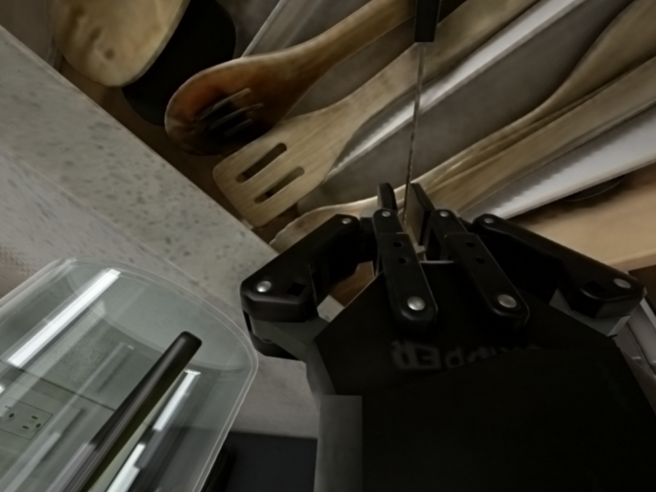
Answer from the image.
please estimate depth for the brown wooden spoon at (319,55)
Answer in a sentence. The brown wooden spoon at (319,55) lies at roughly 15.0 centimetres from the camera.
Going by depth from the camera, is the surface at (311,365) the nearer one relative to the pale wooden spoon at (138,10)? Answer yes or no. yes
Report the depth value at the wooden turner at (455,192). Answer in a sentence. The distance between the lens and the wooden turner at (455,192) is 18.3 centimetres.
how far away is the wooden utensil at (453,39) from the brown wooden spoon at (319,55)
Answer in a sentence. The vector from the brown wooden spoon at (319,55) to the wooden utensil at (453,39) has a length of 7.7 centimetres.
How do the surface at (119,86) and the wooden spatula at (621,52) compare, which is closer to the camera? Answer in a sentence. Comparing the surface at (119,86) and the wooden spatula at (621,52), the smaller distance from the camera belongs to the wooden spatula at (621,52).
ok so the surface at (294,299) and the wooden utensil at (453,39), which one is further away from the camera in this shot
Answer in a sentence. Between the surface at (294,299) and the wooden utensil at (453,39), the object deeper in the scene is the wooden utensil at (453,39).
